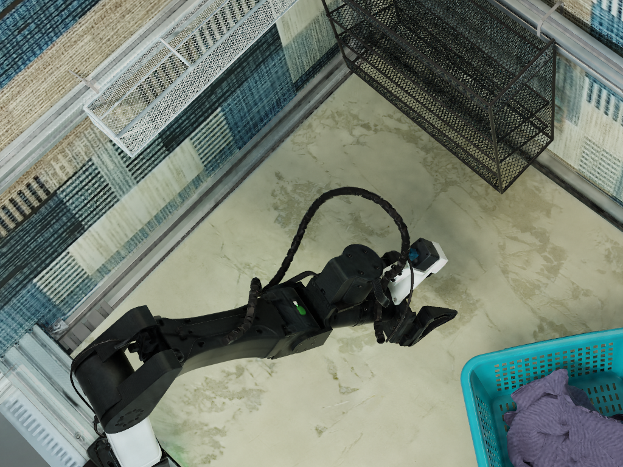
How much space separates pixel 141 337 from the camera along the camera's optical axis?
1.310 m

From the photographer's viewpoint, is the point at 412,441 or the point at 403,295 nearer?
the point at 403,295

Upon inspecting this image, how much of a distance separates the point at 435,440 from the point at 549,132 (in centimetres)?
48.0

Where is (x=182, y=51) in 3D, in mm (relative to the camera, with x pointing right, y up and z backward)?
(-175, 246, -1571)

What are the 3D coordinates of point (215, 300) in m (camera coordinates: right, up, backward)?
(-0.149, -0.104, -1.788)

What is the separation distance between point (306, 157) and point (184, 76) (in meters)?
0.404

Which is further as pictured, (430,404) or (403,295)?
(430,404)

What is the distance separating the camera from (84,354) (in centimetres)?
133.3

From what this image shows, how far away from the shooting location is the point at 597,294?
5.581 feet

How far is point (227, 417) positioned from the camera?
1712 mm

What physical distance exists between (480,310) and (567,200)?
0.220 m

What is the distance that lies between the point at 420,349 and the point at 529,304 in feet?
0.571

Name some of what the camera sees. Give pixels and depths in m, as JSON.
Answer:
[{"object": "black wire mesh rack", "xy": [394, 37], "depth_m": 1.523}, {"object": "white wire mesh basket", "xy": [105, 129], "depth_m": 1.480}, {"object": "teal plastic basket", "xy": [480, 369], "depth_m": 1.592}]

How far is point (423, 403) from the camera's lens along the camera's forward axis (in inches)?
66.02

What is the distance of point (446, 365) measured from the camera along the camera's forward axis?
1.693 metres

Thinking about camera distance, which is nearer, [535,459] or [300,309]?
[300,309]

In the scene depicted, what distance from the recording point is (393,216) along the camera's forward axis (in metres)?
1.441

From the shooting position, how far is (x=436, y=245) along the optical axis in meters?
1.518
